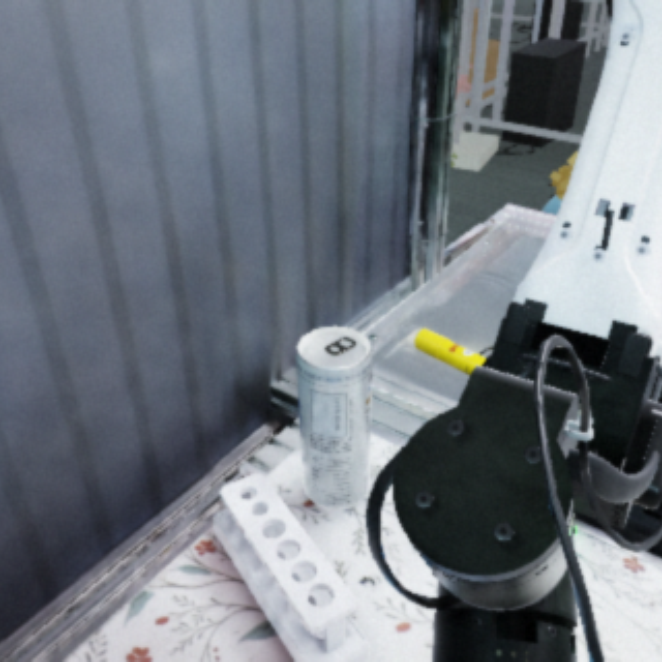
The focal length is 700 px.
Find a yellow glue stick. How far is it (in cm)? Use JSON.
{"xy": [447, 350], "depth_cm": 73.2}
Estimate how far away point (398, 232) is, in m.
0.85
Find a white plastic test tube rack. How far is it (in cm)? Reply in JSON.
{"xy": [284, 553], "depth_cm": 52.4}
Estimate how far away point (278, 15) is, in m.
0.56
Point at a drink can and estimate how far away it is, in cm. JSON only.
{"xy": [340, 435], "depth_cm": 52.8}
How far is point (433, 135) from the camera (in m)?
0.81
